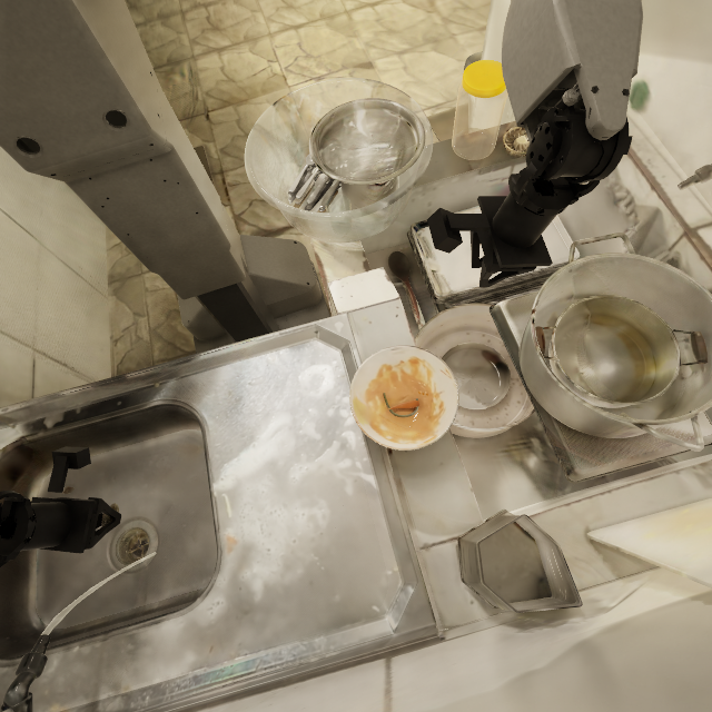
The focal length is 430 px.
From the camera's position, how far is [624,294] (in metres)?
0.939

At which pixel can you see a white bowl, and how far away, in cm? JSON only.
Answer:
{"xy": [411, 383], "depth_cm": 74.6}

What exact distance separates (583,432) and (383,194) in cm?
69.7

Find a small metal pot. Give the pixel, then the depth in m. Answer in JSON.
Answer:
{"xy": [632, 364], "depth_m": 0.901}

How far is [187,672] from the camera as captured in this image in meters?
0.629

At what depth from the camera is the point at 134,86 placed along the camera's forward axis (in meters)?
0.586

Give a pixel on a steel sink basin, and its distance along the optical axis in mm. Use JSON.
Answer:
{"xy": [112, 429], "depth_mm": 836}

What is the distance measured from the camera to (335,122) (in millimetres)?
1044

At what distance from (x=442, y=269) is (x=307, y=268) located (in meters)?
0.510

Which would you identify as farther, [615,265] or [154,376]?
[615,265]

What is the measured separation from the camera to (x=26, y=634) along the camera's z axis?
0.747 metres

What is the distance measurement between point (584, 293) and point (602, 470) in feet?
1.262

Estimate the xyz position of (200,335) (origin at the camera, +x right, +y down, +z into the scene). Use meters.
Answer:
(-0.546, -0.072, 1.523)

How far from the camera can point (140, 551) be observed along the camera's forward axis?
83.2 cm

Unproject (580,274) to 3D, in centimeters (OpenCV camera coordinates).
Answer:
(46.4, -16.9, 89.6)

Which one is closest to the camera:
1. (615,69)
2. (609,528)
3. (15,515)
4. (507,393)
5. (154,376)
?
(615,69)

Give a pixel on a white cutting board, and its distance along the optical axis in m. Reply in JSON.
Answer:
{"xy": [688, 534], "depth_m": 0.532}

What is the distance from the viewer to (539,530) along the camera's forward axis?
527mm

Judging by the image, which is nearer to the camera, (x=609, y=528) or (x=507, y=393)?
(x=609, y=528)

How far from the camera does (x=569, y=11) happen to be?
36.4 centimetres

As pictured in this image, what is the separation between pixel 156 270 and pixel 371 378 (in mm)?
546
